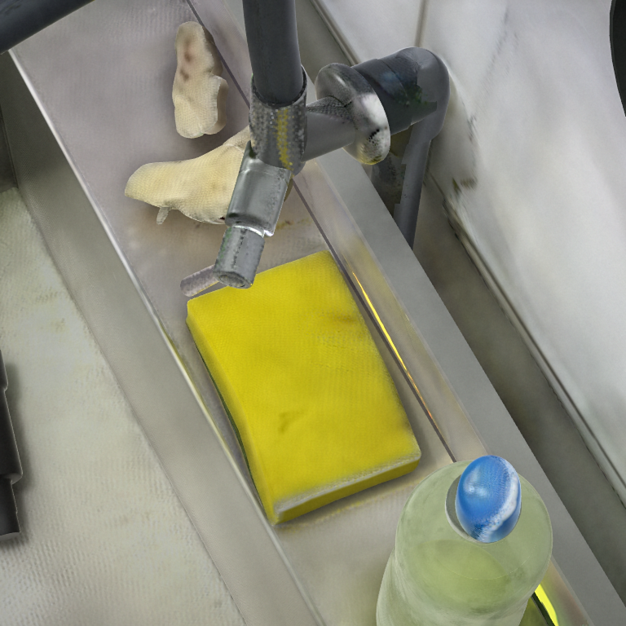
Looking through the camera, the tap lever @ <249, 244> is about 0.931 metres away.
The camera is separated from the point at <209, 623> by 1.285 metres.
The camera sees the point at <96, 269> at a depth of 1.212 metres.
